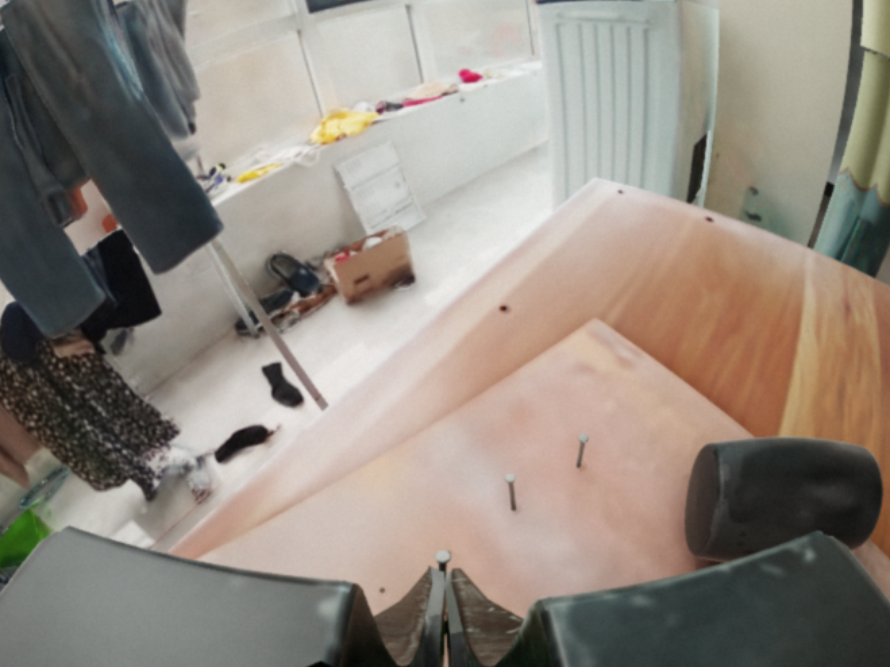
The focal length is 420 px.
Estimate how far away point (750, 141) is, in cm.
99.5
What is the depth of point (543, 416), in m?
0.211
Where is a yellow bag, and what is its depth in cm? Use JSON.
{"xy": [342, 119], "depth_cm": 161.3}
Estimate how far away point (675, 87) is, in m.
0.874
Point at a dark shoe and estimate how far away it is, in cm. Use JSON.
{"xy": [300, 274], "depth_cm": 153.5}
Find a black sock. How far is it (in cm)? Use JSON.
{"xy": [274, 378], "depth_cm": 129.9}
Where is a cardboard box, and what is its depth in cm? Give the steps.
Location: (385, 258)
Edge pixels: (333, 280), (410, 249)
Apparent size = √((410 − 333)² + (280 − 249)²) = 83 px
Real size ≈ 30.2 cm
Distance = focal length × real size / apparent size = 420 × 30.2 / 83 = 152.8 cm
